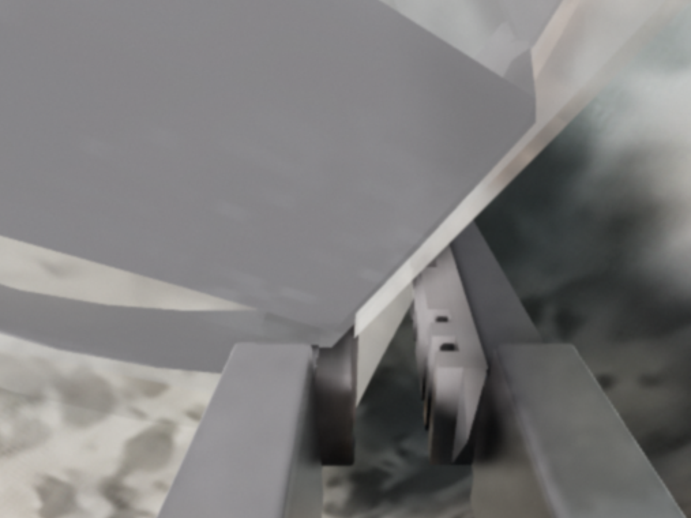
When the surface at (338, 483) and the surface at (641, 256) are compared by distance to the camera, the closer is the surface at (641, 256).
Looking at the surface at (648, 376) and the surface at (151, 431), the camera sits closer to the surface at (648, 376).
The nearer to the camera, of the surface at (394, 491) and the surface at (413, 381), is the surface at (413, 381).
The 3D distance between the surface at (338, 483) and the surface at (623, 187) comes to 0.119 metres.
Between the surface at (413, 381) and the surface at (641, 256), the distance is 0.064 metres.
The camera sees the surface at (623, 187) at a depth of 0.100 metres.
